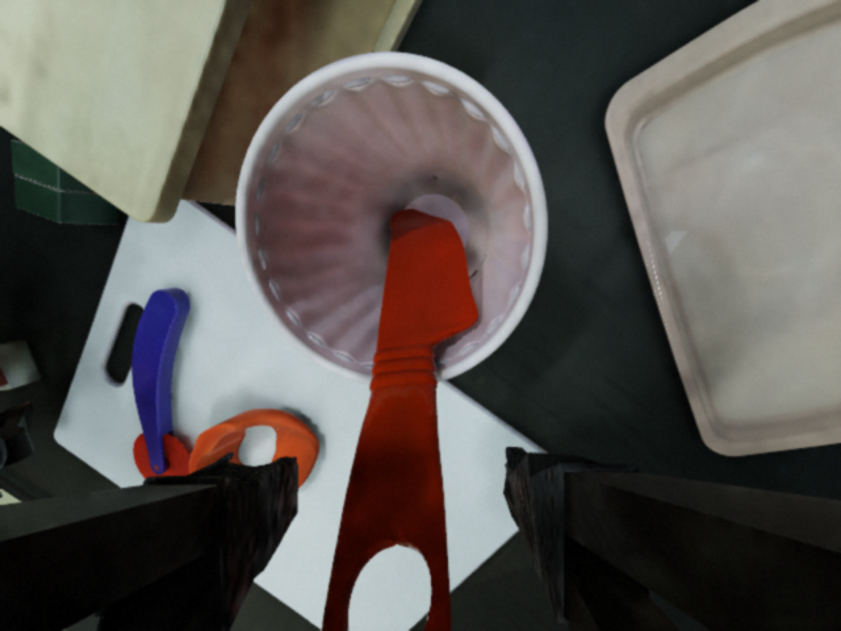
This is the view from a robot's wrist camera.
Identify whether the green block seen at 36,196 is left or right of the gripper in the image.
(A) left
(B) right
A
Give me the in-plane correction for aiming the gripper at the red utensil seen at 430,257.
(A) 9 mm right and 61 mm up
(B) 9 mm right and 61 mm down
A
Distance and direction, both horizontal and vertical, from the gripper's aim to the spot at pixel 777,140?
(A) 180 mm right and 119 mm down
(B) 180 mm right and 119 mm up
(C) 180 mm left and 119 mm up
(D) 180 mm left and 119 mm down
B
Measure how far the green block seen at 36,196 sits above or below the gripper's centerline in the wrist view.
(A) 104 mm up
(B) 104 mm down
A
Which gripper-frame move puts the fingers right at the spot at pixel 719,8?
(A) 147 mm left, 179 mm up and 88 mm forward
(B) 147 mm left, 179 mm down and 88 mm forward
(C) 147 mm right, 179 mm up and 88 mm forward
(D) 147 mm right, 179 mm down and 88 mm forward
C
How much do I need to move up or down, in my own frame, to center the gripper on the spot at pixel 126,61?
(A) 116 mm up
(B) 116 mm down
A
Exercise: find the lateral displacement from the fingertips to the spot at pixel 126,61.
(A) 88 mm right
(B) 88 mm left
B
